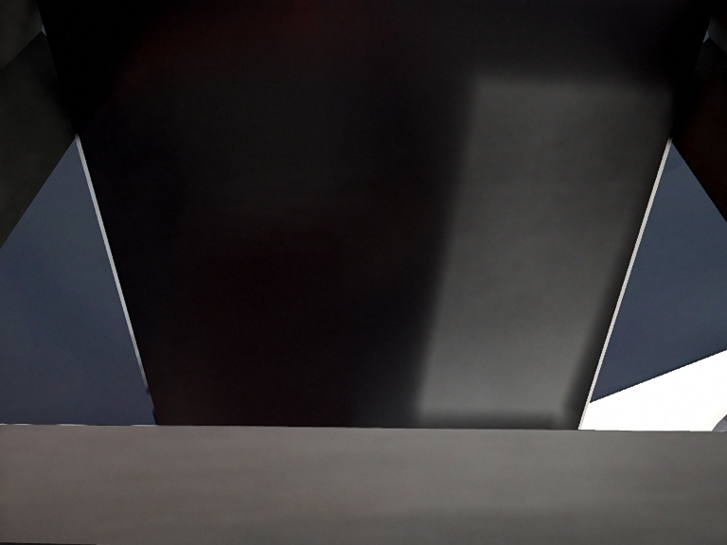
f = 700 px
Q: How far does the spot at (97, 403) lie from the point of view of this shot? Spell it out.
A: Two hundred forty-one millimetres.
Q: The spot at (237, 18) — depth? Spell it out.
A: Eighty millimetres.
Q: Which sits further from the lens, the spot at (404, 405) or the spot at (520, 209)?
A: The spot at (404, 405).
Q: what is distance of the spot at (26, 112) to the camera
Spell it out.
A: Eighty-two millimetres.
